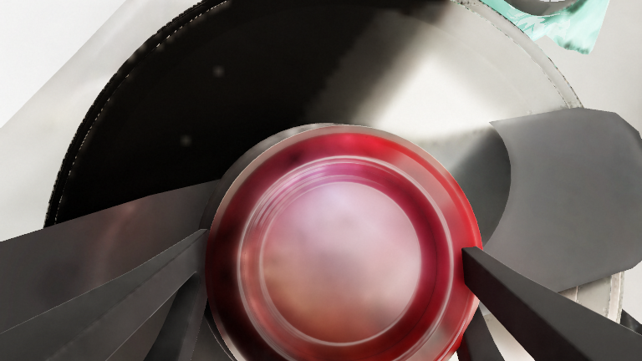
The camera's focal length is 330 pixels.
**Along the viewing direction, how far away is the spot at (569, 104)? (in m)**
About 0.168 meters.

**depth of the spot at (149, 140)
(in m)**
I'd say 0.153 meters.

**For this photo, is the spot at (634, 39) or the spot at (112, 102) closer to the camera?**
The spot at (112, 102) is nearer the lens.

